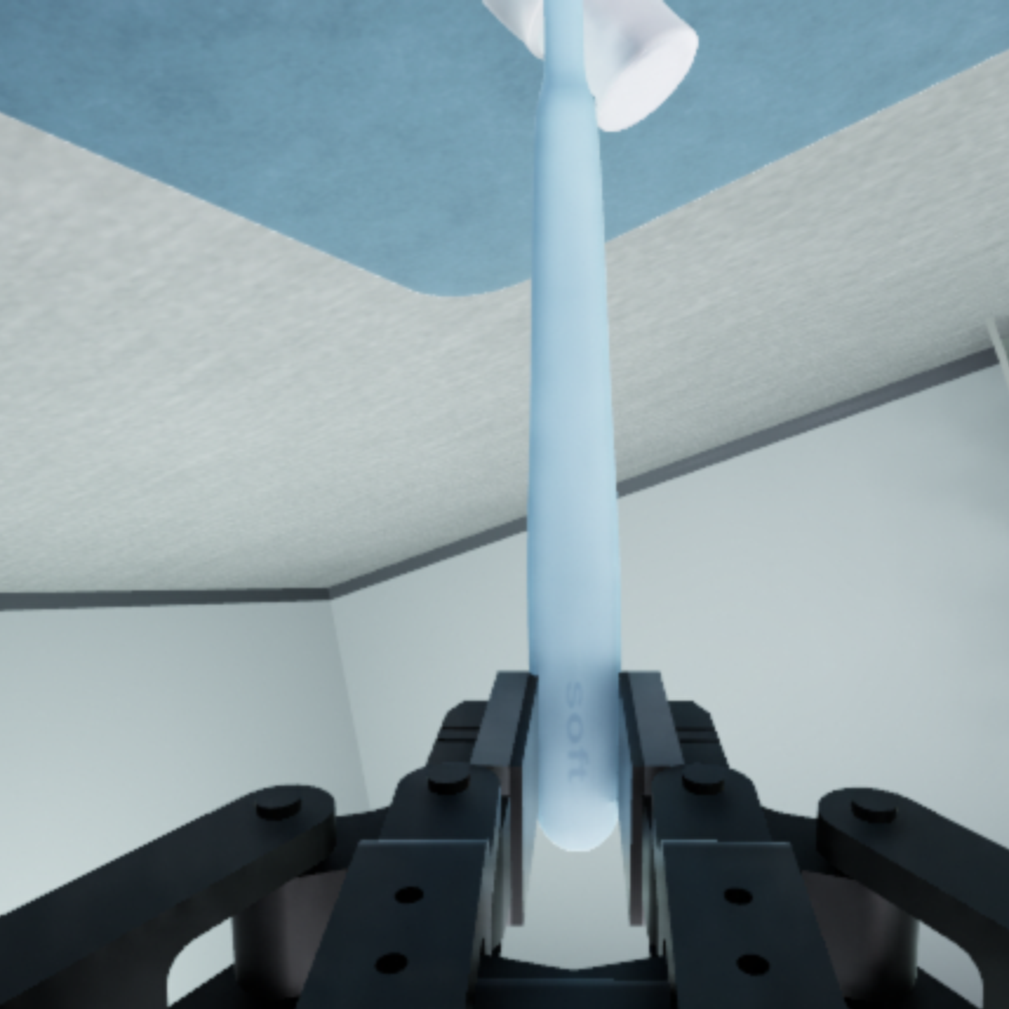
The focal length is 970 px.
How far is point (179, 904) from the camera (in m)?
0.090
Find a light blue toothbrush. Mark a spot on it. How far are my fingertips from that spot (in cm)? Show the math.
Where the fingertips would meet: pixel (578, 746), depth ~ 15.2 cm
Light blue toothbrush: pixel (575, 734), depth ~ 15.2 cm
Forward = object depth - fingertip depth = 15.2 - 15.2 = 0.0 cm
Right of the fingertips ~ 0.0 cm
Down from the fingertips ~ -0.2 cm
Total distance = sqrt(forward**2 + right**2 + down**2) = sqrt(0.0**2 + 0.0**2 + (-0.2)**2) = 0.2 cm
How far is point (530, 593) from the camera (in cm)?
14.9
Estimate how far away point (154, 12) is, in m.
0.406
